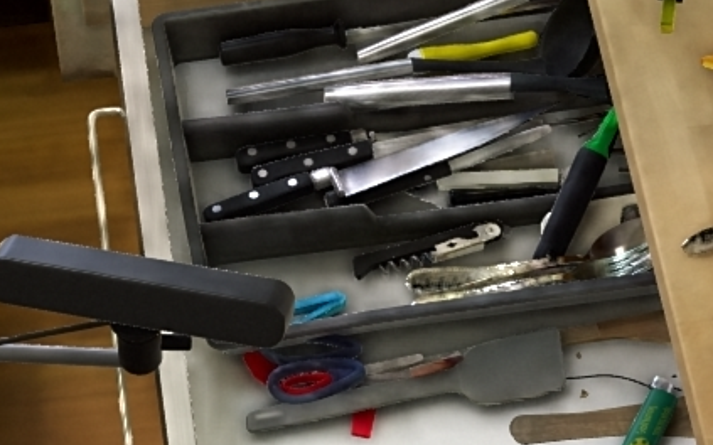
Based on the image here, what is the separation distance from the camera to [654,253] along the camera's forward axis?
2096mm

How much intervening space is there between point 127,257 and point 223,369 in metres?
0.655

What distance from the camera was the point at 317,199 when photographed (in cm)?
234.6

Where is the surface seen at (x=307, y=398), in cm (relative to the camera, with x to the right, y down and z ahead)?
(-3.8, 13.9, 221.5)

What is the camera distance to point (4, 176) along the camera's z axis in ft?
10.636

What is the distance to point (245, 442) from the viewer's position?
220.9cm

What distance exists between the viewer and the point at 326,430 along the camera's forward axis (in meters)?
2.217

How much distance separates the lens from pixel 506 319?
2.281 meters

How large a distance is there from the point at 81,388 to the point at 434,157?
0.855 metres

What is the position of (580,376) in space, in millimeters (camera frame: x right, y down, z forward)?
(178, 123, 2247)

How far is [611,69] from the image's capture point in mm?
2195

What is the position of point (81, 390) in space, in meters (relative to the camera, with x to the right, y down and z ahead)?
(-0.300, 0.183, 3.072)

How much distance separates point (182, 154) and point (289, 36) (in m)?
0.165

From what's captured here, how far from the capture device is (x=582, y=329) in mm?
2265

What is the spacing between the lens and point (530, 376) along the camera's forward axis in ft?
7.330
